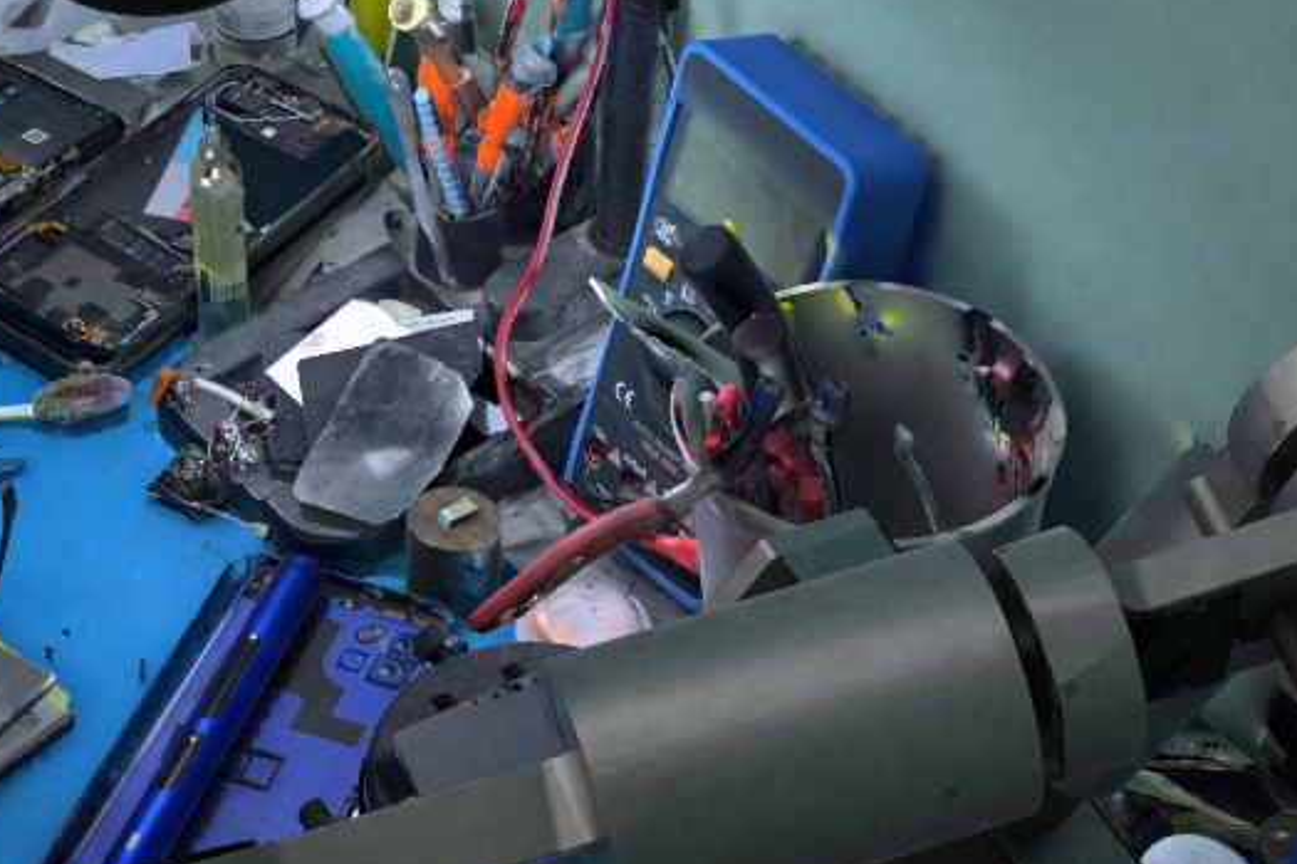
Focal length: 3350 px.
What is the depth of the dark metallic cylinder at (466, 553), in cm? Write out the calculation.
True span ≈ 3.2 cm
Edge pixels: (406, 553), (501, 553)
Span in the image = 501 - 406 = 95 px
Distance = focal length * true span / span in the image = 3350 * 3.2 / 95 = 112.8 cm
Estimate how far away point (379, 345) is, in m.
1.185
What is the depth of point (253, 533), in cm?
114.9
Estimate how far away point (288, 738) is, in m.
1.092
